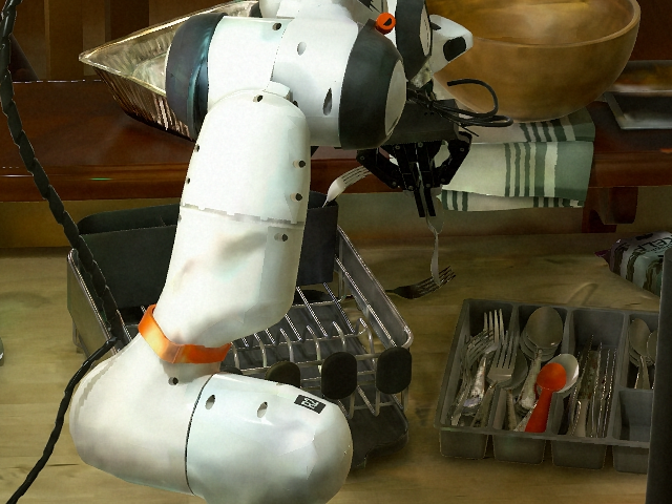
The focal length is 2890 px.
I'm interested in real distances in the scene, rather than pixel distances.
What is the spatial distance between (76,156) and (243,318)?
96.4cm

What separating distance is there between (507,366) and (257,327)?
0.77m

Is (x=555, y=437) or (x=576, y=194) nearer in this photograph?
(x=555, y=437)

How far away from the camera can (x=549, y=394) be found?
3161mm

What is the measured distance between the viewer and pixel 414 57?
9.640 feet

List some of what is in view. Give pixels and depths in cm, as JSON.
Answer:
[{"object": "knife", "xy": [582, 365], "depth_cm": 323.7}, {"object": "fork", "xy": [499, 374], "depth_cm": 320.7}]

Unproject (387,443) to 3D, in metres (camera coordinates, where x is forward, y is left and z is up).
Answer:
(3.062, -0.055, -0.203)

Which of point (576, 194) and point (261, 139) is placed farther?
point (576, 194)

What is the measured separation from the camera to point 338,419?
8.140ft

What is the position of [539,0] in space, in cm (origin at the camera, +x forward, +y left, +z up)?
(361.5, -25.4, 31.4)

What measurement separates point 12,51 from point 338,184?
5.043ft

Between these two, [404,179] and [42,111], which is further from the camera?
[42,111]

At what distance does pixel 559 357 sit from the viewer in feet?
10.61

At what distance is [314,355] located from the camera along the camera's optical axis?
3.25 metres

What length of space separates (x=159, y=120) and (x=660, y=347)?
143.0 cm

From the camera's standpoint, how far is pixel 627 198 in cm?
346.1

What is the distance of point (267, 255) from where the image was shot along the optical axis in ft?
8.11

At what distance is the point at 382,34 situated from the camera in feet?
8.54
